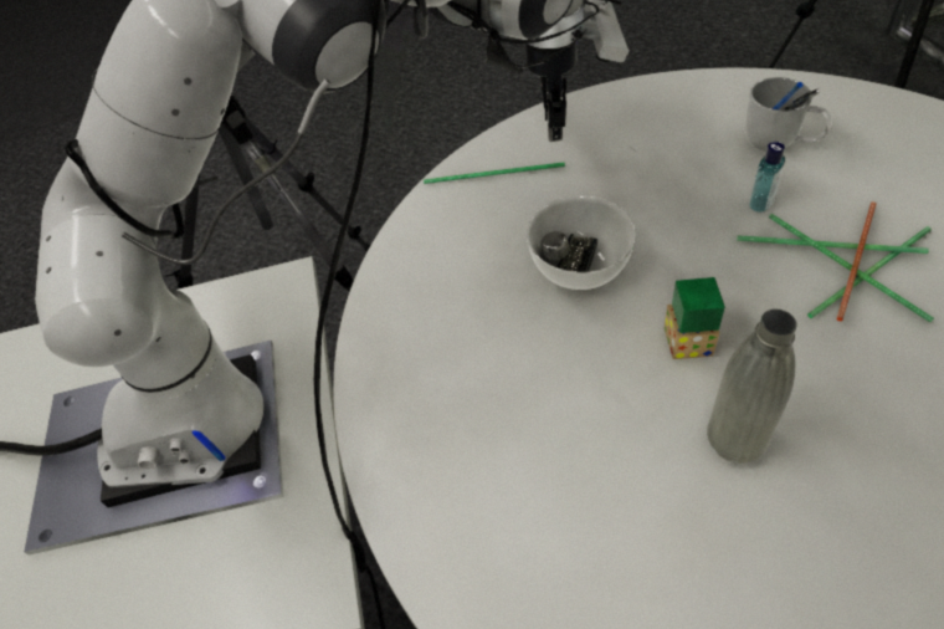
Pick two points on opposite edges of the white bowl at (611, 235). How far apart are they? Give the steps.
True size ≈ 14.8 cm
Edge pixels: (528, 242), (634, 242)
Apparent size = 634 - 528 = 106 px
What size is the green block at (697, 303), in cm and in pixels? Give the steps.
True size ≈ 6.8 cm
Edge pixels: (696, 278), (700, 331)
Apparent size = sqrt((700 - 696)^2 + (331 - 278)^2) = 53 px
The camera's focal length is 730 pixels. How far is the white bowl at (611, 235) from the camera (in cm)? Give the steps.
Depth = focal length * true size / apparent size = 730 * 14.8 / 106 = 101.9 cm
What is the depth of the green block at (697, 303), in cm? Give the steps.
Depth = focal length * true size / apparent size = 730 * 6.8 / 53 = 93.7 cm
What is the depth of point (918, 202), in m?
1.096
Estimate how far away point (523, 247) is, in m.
1.148
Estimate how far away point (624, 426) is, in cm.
92.2
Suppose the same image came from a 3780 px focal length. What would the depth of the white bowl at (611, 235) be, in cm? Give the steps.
Depth = focal length * true size / apparent size = 3780 * 14.8 / 106 = 527.8 cm
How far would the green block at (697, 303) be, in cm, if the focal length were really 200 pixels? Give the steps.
Depth = focal length * true size / apparent size = 200 * 6.8 / 53 = 25.7 cm
